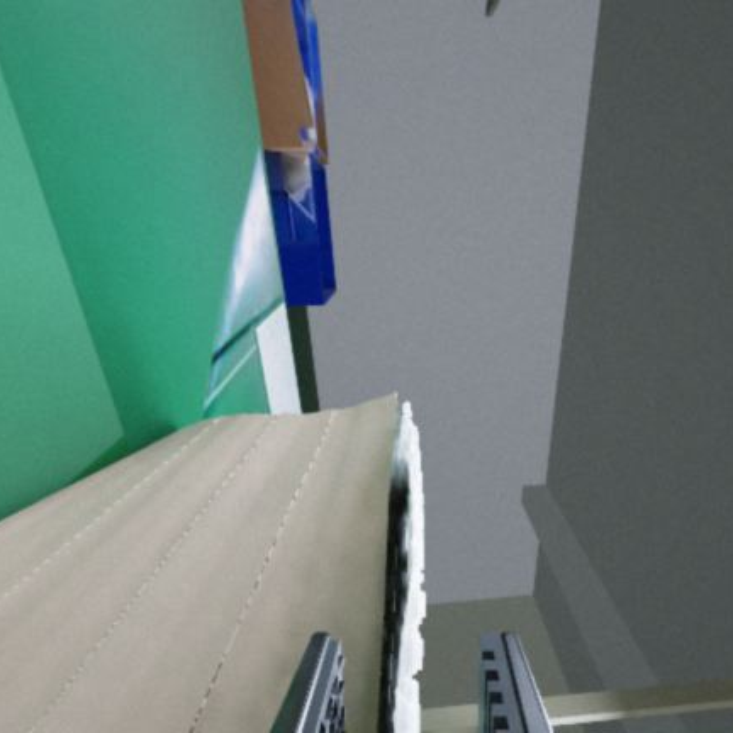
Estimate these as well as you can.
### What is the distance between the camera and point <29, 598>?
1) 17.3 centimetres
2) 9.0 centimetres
1

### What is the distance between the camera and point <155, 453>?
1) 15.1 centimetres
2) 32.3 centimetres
2

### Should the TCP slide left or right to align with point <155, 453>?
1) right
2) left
2

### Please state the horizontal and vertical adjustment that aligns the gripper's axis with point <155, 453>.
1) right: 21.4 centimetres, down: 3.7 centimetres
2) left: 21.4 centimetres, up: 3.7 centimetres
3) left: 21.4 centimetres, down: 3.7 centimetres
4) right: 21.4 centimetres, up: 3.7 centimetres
3

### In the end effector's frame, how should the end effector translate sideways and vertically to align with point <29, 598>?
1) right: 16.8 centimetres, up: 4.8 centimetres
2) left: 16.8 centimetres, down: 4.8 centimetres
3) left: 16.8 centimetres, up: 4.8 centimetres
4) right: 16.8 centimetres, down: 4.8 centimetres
2

